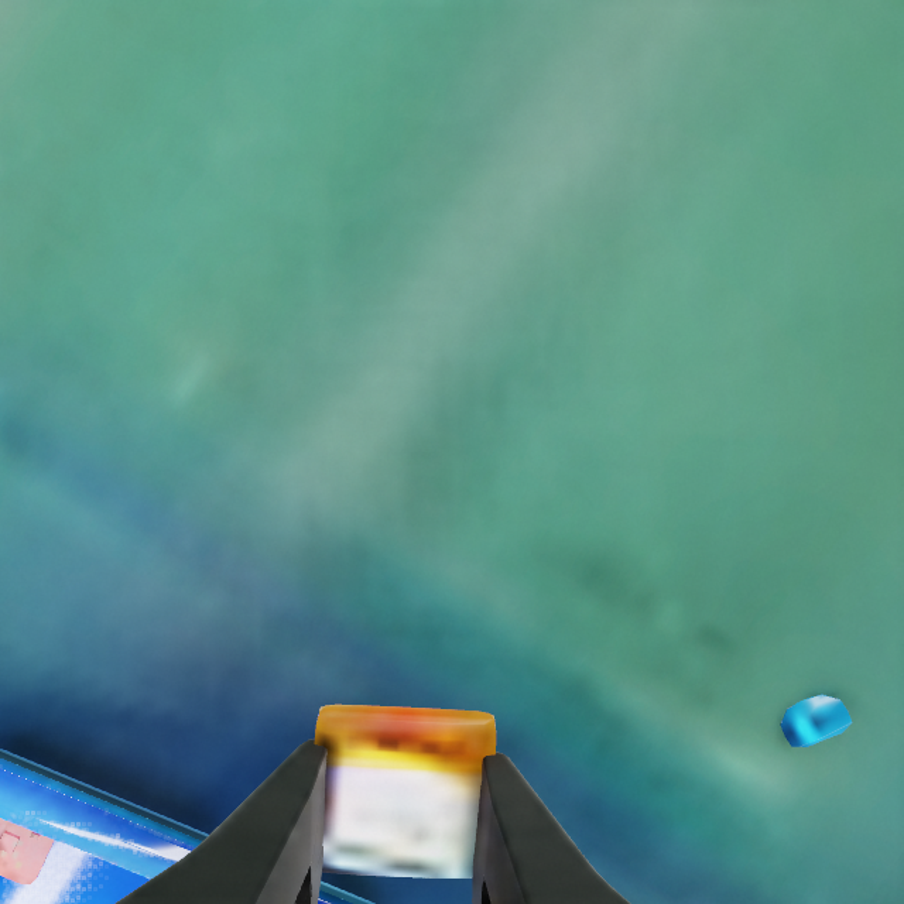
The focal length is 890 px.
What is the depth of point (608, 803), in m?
0.182
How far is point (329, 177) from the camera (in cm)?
16.0
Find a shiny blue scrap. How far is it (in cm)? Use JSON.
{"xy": [810, 712], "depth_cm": 17.7}
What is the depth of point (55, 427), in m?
0.167
